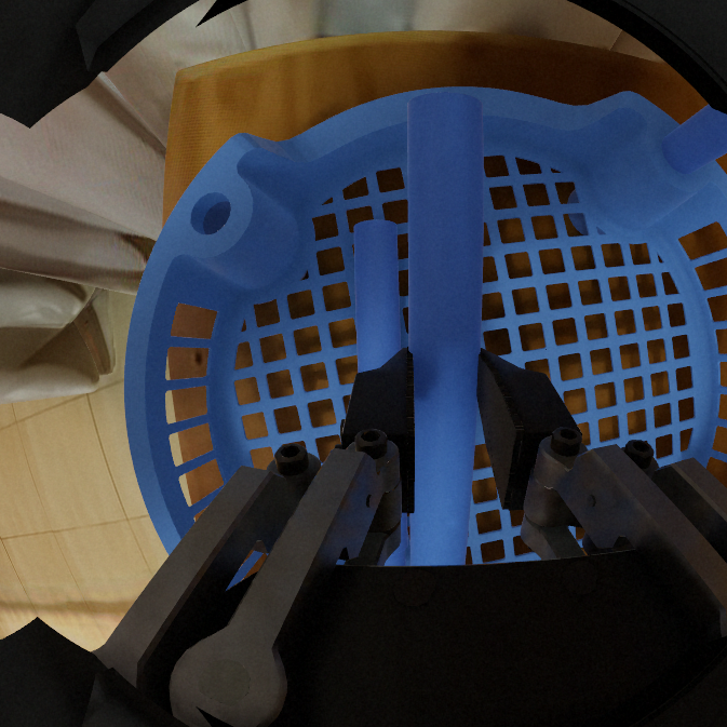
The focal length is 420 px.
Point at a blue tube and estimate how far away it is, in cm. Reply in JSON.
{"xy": [431, 320], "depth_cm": 11.0}
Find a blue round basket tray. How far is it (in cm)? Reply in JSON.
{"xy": [251, 198], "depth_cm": 14.5}
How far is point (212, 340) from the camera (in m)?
0.198
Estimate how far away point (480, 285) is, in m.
0.110
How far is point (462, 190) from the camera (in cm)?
9.7
